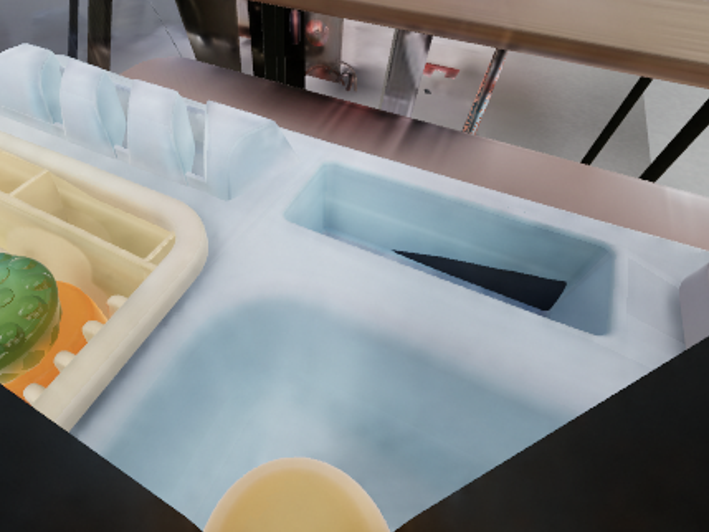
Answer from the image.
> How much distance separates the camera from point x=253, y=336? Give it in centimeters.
11.5 centimeters
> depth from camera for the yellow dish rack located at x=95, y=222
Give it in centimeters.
12.5 centimeters
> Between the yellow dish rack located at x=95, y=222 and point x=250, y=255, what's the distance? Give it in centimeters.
6.3 centimeters
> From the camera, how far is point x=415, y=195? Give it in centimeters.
14.3 centimeters
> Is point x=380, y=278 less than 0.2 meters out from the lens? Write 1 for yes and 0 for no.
1
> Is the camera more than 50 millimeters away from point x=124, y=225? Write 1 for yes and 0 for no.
1
